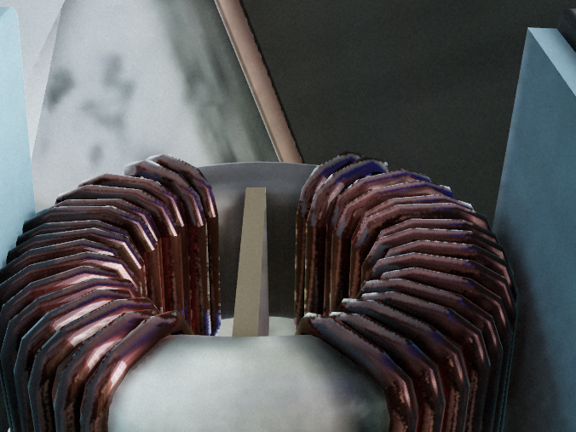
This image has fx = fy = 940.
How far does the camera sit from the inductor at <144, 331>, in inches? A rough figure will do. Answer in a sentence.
Measured from the camera, the inductor at <144, 331> is 2in away.
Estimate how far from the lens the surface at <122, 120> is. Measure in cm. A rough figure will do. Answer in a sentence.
The camera is separated from the surface at <122, 120> by 16cm.
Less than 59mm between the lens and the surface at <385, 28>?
no
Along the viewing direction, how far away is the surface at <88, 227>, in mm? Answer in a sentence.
The surface at <88, 227> sits 68mm from the camera.
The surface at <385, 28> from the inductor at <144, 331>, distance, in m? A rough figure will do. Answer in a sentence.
The straight-line distance between the surface at <385, 28> and the inductor at <144, 331> is 0.10m.
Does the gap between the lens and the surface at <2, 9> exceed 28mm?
yes
